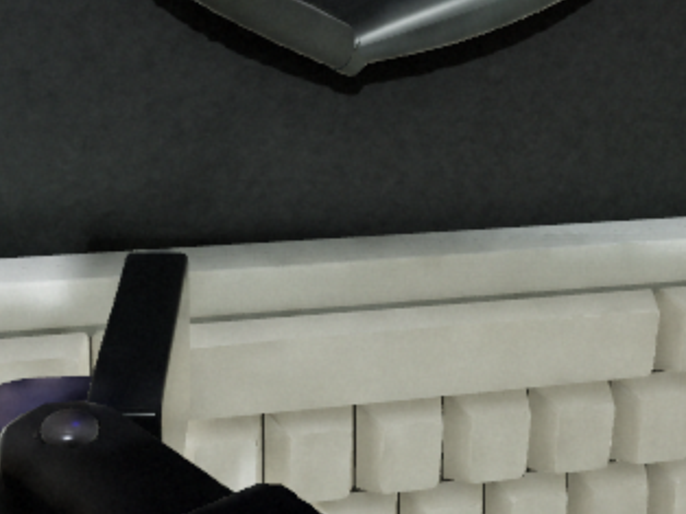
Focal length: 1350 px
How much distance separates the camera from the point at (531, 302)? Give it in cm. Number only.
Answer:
27.8
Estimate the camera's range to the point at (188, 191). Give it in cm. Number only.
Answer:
27.0
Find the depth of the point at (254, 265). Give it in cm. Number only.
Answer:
26.0
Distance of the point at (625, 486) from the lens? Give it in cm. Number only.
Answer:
28.8
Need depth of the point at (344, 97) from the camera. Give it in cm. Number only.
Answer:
27.4
